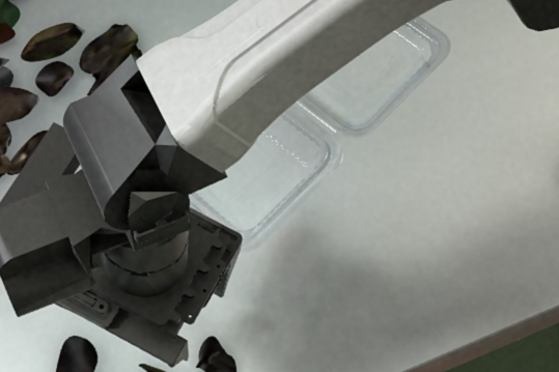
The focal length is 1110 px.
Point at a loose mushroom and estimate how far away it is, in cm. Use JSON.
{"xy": [216, 365], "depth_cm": 89.8}
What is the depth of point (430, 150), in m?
0.958
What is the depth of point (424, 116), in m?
0.974
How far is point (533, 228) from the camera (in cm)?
90.9
